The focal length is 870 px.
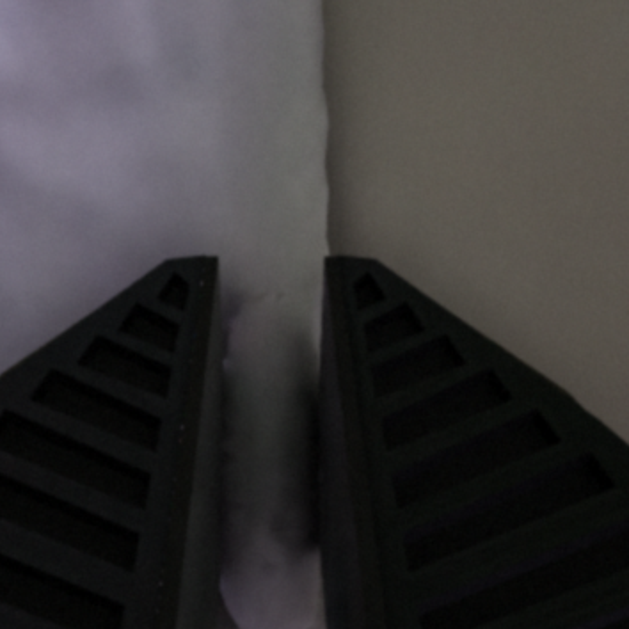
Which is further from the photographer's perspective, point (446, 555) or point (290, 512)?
point (290, 512)

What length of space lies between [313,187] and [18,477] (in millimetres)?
55

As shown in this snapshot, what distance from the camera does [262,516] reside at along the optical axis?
0.07 metres

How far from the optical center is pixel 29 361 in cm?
6.2

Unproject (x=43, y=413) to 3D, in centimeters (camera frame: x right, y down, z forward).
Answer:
(-1.8, 0.7, 5.8)

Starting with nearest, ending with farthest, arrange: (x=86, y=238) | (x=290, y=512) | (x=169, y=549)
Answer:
1. (x=169, y=549)
2. (x=290, y=512)
3. (x=86, y=238)

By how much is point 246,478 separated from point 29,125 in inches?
2.15

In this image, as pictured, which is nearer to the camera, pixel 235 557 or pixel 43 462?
pixel 43 462

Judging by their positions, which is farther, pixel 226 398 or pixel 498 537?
pixel 226 398

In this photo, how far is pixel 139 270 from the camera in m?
0.10

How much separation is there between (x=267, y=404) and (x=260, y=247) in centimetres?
2.3

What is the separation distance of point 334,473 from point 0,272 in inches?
2.29

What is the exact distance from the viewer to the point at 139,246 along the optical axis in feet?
0.32

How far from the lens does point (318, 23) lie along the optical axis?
0.10 metres

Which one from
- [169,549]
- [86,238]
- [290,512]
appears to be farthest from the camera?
[86,238]

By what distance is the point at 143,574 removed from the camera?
48mm

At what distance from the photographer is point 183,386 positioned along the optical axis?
6.0 centimetres

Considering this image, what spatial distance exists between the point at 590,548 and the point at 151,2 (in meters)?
0.08

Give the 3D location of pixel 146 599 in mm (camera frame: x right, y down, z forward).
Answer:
(-9, 15, 46)

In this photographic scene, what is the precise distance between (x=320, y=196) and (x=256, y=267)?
1.2 cm

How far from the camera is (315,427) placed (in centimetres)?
8.1

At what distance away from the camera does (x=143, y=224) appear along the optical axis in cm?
9.8

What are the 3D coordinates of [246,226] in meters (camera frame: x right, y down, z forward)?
(-0.007, -0.010, 0.095)
